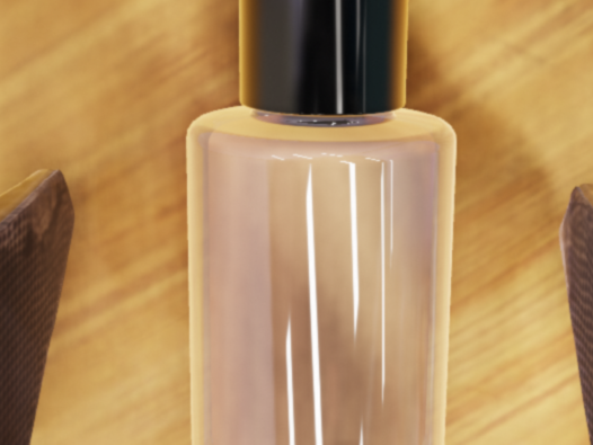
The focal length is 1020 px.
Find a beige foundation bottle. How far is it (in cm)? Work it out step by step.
Location: (268, 239)
Opposite edges: (187, 213), (453, 213)
Size in pixels = 453 - 187 = 266 px
Physical size: about 3.5 cm
Depth = focal length * physical size / size in pixels = 1020 * 3.5 / 266 = 13.4 cm
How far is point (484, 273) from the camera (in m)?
0.165
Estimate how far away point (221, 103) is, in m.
0.157
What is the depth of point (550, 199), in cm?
16.3
